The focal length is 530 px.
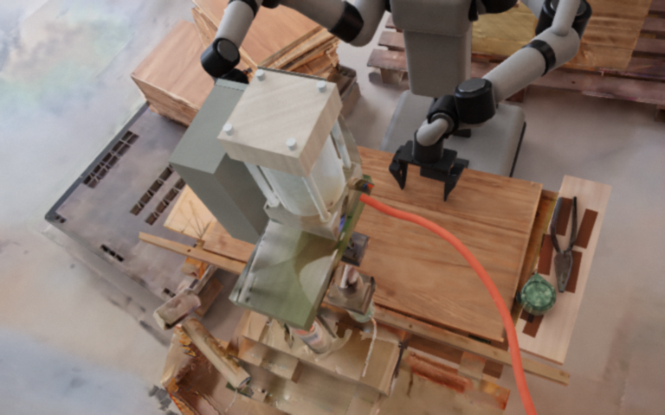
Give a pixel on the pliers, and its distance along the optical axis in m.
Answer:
(564, 257), 0.961 m

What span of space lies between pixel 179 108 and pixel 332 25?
1013mm

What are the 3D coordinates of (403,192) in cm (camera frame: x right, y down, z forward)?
(14.8, -3.2, 111.1)

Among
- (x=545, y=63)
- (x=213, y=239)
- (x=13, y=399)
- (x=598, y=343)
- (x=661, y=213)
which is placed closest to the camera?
(x=545, y=63)

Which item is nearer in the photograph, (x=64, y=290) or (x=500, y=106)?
(x=500, y=106)

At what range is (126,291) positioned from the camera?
209.7 centimetres

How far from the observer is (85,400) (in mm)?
1912

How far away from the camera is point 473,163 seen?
1835 millimetres

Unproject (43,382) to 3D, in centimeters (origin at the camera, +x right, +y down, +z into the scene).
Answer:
(-107.7, 65.4, 198.0)

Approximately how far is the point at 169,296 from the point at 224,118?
4.297ft

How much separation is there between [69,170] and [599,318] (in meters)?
2.28

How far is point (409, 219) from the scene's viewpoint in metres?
0.77

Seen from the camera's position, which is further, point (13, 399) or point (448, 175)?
point (13, 399)

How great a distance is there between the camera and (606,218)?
1.84 metres

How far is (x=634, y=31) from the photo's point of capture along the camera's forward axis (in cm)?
182.4

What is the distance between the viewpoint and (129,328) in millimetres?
2015

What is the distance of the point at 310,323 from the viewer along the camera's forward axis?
78.0cm

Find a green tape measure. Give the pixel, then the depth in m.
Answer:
(536, 291), 0.920 m

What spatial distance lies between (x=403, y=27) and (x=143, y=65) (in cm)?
125.7
